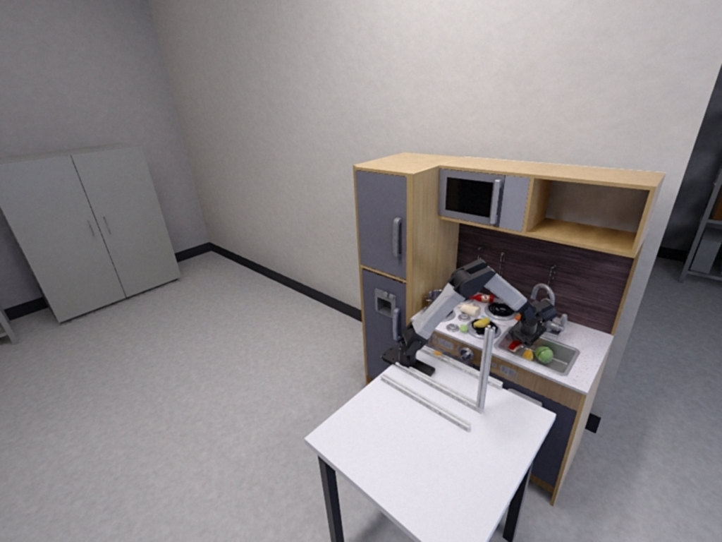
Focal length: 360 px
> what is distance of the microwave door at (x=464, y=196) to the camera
1.40 meters
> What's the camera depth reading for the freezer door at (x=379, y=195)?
1.46 meters
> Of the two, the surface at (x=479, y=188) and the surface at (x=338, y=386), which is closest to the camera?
The surface at (x=479, y=188)
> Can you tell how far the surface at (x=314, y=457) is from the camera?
1.68 meters
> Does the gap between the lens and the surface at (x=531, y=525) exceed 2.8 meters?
No
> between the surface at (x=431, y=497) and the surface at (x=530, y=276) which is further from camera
The surface at (x=530, y=276)
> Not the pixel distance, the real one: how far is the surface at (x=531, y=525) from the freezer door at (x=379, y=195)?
1.39 meters
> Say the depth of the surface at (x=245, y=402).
2.01 meters
